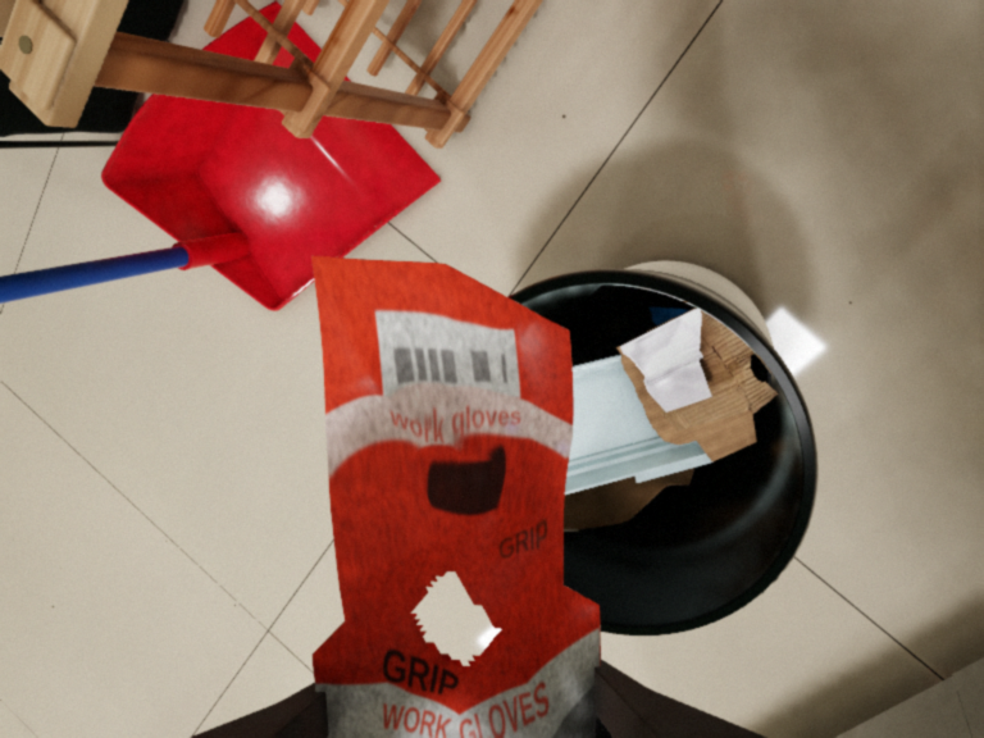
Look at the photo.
wrist cam up-down from the tool axis to the wooden rack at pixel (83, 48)	Up 188 millimetres
the wooden rack depth estimate	328 millimetres
the wooden rack L-R distance from jaws	Left 175 millimetres
